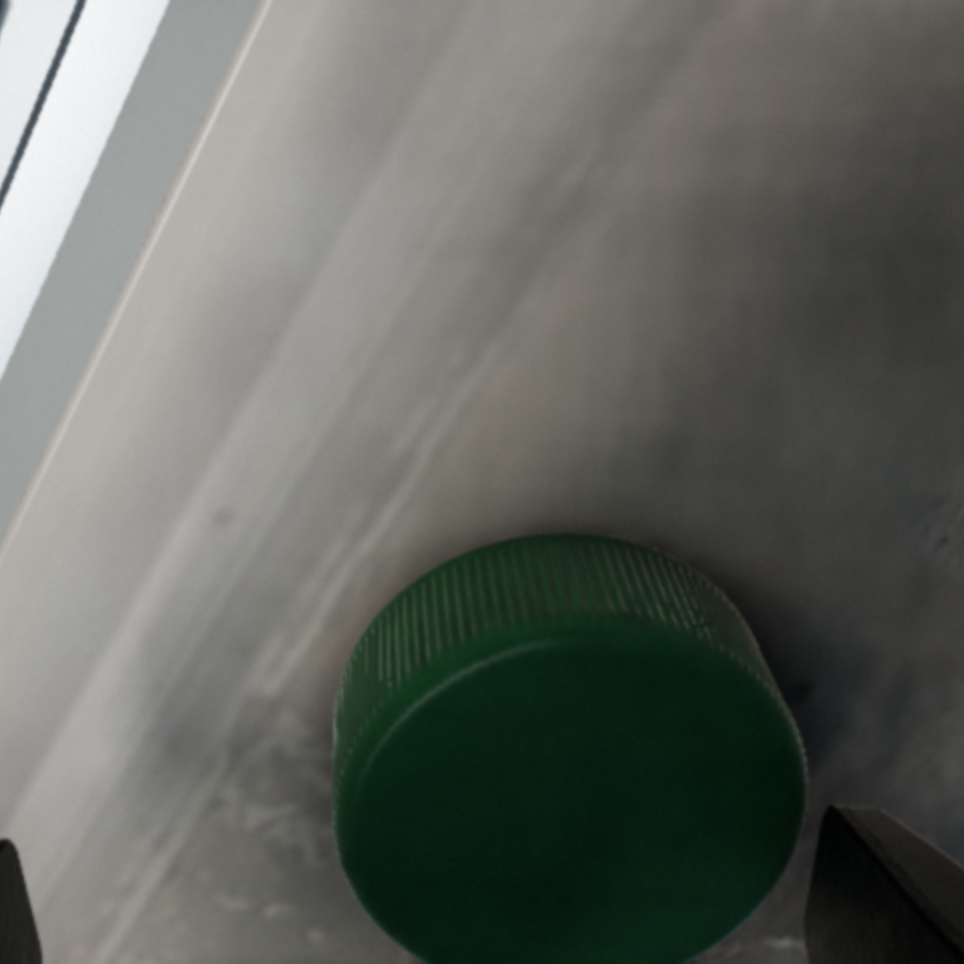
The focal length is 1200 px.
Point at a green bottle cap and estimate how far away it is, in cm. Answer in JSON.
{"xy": [501, 719], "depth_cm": 9.3}
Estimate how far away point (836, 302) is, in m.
0.093
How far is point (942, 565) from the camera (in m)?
0.104
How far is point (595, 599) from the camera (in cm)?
9.3
